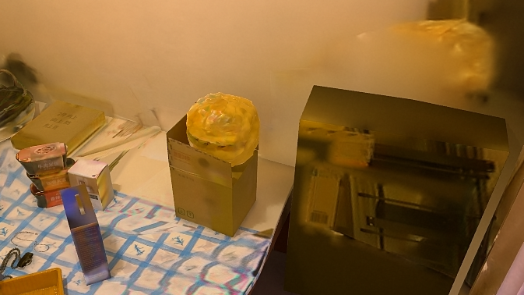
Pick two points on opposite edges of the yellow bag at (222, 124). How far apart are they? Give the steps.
Actual size ≈ 28.6 cm
Edge pixels: (190, 108), (258, 142)
Apparent size = √((258 - 190)² + (142 - 108)²) = 76 px
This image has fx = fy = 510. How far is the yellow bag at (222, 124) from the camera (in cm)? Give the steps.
Distance = focal length × actual size / apparent size = 510 × 28.6 / 76 = 191.9 cm
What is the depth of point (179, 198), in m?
2.10
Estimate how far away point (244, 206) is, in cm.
212.6
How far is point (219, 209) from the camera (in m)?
2.02
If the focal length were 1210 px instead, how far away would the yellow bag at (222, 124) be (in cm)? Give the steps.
Distance = focal length × actual size / apparent size = 1210 × 28.6 / 76 = 455.3 cm
